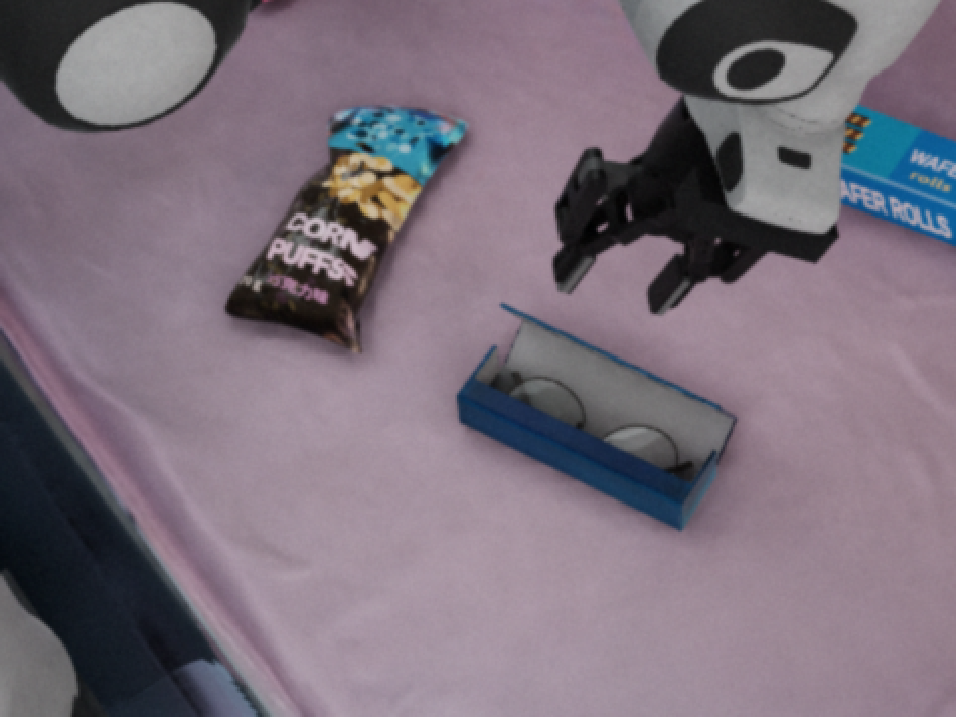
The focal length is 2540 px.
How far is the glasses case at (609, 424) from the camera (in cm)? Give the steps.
Real size ≈ 16.9 cm
Edge pixels: (481, 361), (716, 476)
Apparent size = √((716 − 481)² + (476 − 361)²) = 262 px
Depth = focal length × real size / apparent size = 2540 × 16.9 / 262 = 163.8 cm
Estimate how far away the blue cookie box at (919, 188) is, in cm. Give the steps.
Real size ≈ 6.5 cm
Edge pixels: (905, 227), (939, 136)
Apparent size = √((939 − 905)² + (227 − 136)²) = 97 px
Depth = focal length × real size / apparent size = 2540 × 6.5 / 97 = 170.2 cm
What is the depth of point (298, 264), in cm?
165.4
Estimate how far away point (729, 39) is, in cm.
128.8
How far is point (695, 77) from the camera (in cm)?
130.7
